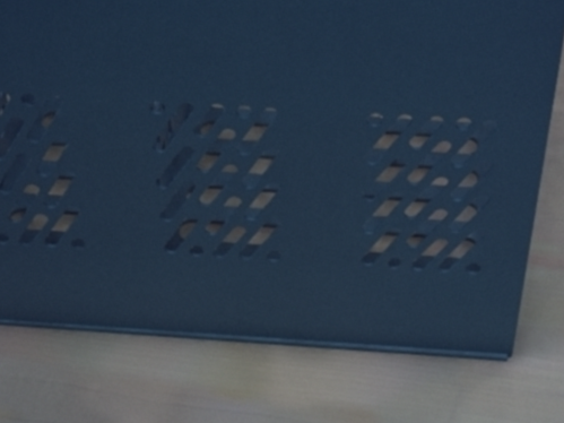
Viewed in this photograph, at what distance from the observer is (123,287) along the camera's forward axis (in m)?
0.610

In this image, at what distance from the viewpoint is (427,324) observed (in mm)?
607

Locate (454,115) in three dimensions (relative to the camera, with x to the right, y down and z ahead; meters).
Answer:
(0.064, -0.035, 0.521)

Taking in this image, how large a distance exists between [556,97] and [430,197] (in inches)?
4.20

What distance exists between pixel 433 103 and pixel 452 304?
113mm

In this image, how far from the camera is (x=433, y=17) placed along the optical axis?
19.28 inches

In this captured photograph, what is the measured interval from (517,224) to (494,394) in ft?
0.284

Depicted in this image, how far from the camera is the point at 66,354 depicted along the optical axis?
62.3 cm

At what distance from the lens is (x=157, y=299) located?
24.12 inches

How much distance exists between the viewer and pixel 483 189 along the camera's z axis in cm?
54.7

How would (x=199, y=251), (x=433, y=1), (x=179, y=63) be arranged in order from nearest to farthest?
(x=433, y=1) < (x=179, y=63) < (x=199, y=251)

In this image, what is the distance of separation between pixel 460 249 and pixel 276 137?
161 millimetres

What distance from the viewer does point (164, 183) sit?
679 mm

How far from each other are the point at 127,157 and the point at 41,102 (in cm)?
4.1

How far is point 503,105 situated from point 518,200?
50 millimetres

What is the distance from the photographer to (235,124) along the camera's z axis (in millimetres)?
535

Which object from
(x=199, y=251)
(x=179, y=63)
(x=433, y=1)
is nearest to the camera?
(x=433, y=1)

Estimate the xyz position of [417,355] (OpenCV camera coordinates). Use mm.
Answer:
(60, 63, 620)

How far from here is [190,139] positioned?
543 mm

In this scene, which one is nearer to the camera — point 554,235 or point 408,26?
point 408,26

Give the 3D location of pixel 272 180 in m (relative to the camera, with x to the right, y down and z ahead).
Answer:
(-0.004, -0.012, 0.554)

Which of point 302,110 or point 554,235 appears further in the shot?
point 554,235
